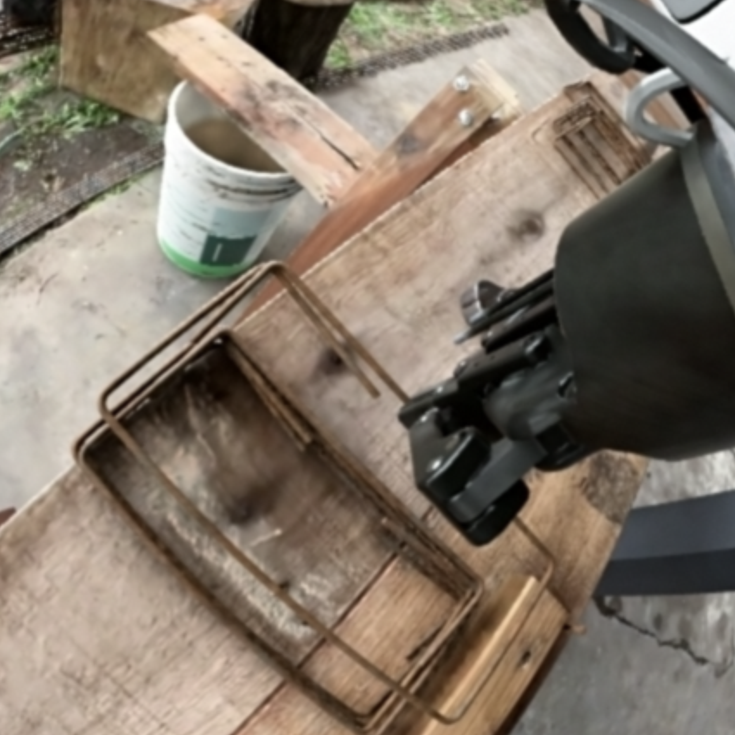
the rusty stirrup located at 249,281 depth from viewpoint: 21.5 cm
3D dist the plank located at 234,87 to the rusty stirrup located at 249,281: 73.2 cm
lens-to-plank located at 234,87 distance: 76.3 cm
